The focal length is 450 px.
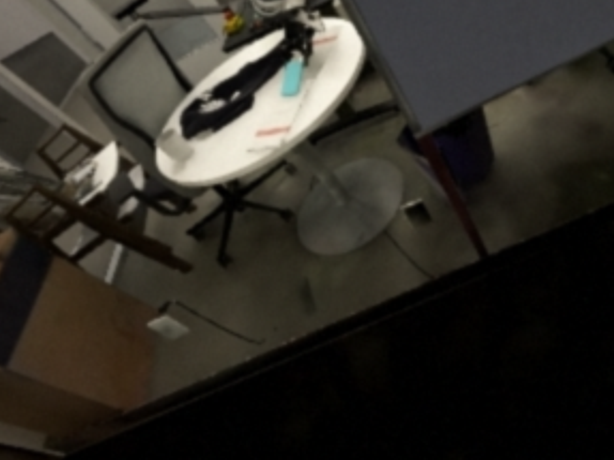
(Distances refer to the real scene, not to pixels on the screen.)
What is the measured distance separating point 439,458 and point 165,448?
116.8cm

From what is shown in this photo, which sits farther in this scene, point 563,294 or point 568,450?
point 563,294

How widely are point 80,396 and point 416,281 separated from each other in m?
1.354

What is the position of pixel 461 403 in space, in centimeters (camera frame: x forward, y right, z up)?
(140.4, 51.4, -56.6)

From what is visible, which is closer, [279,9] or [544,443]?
[544,443]

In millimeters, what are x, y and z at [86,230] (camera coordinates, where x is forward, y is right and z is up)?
(2756, -1069, 13)

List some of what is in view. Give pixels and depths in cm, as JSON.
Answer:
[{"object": "office chair", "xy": [142, 67], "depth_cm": 198.8}]

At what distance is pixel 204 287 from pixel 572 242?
5.965 feet

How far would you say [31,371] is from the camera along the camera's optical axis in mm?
1941

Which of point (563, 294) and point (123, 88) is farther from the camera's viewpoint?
point (123, 88)

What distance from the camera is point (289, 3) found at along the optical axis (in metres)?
1.609

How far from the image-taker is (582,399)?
1.182m

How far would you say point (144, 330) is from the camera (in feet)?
8.079

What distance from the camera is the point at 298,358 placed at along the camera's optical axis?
6.271ft

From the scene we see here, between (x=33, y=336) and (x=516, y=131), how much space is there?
2107mm

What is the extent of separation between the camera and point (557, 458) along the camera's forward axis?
1152 mm

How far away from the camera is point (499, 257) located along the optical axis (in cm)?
152.9

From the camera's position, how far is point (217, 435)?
1935mm
